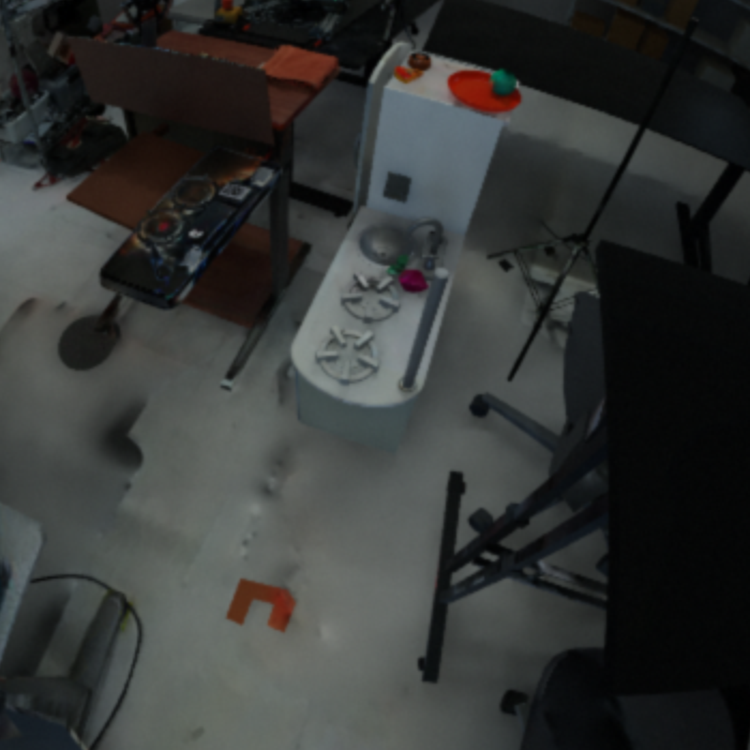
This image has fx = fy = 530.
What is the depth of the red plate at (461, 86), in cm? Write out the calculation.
Actual span ≈ 18.2 cm
Edges: (447, 79), (518, 103)
Span in the image = √((518 − 447)² + (103 − 79)²) = 75 px
Distance from the camera = focal length × actual span / span in the image = 530 × 18.2 / 75 = 128.6 cm
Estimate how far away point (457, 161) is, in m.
1.262
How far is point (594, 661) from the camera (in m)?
0.781
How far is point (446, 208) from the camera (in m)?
1.385
